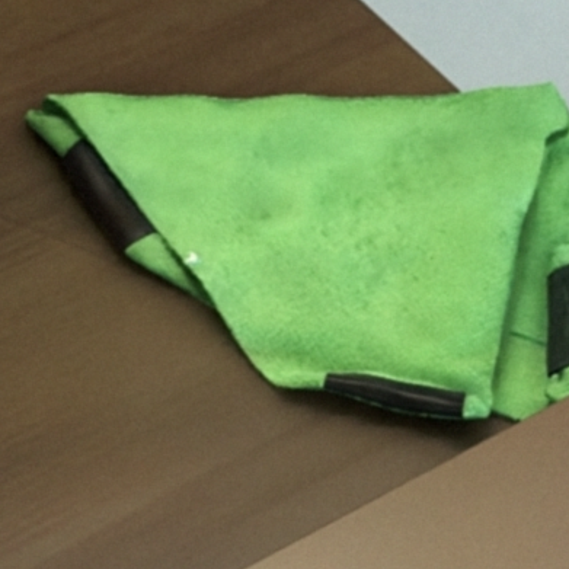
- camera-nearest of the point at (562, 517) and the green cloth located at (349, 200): point at (562, 517)
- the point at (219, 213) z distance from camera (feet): 5
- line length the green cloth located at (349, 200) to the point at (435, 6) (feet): 4
